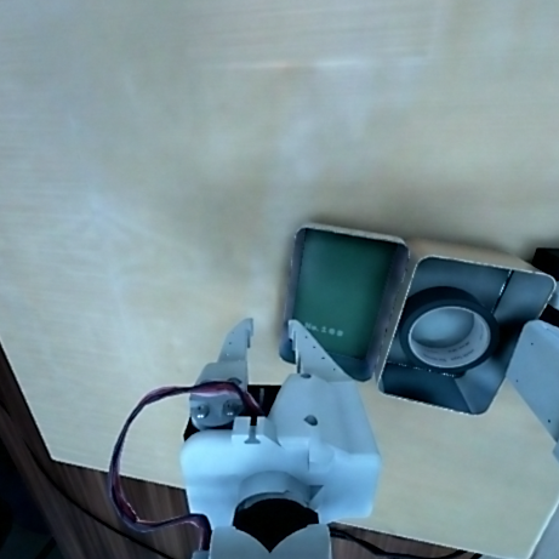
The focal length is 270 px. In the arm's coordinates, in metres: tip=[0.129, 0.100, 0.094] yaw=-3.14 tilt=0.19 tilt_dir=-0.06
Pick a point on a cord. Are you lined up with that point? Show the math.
Cord: at (363, 545)
Spot straight below the gripper: (279, 288)
Gap right in the image ≈ 0.105 m
Gap up in the image ≈ -0.342 m
Image right, in the arm's axes = (cos(yaw), sin(yaw)) = (cos(-3.14), sin(-3.14)) = (-1.000, -0.002)
Image up, in the arm's axes = (-sin(yaw), cos(yaw)) = (0.002, -1.000)
Move = gap right × image right + gap up × image up = 0.105 × (-1.000, -0.002) + (-0.342) × (0.002, -1.000) = (-0.106, 0.342) m
Target = tip + move = (0.129, 0.100) + (-0.106, 0.342) = (0.023, 0.442) m
Length of the move = √((-0.106)² + 0.342²) = 0.358 m
Lined up (within 0.02 m)? 0.358 ≥ 0.02, so no
